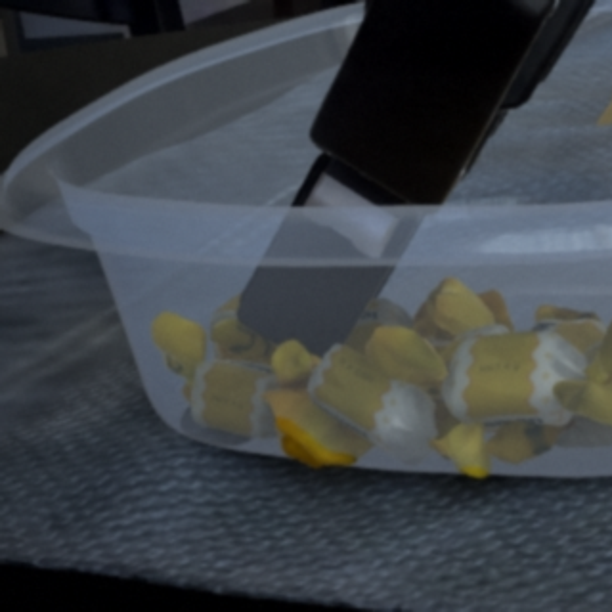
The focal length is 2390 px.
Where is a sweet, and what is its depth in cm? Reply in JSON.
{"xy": [329, 458], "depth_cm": 42.6}
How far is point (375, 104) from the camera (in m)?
0.41
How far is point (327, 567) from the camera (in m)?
0.40
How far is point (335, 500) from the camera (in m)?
0.43
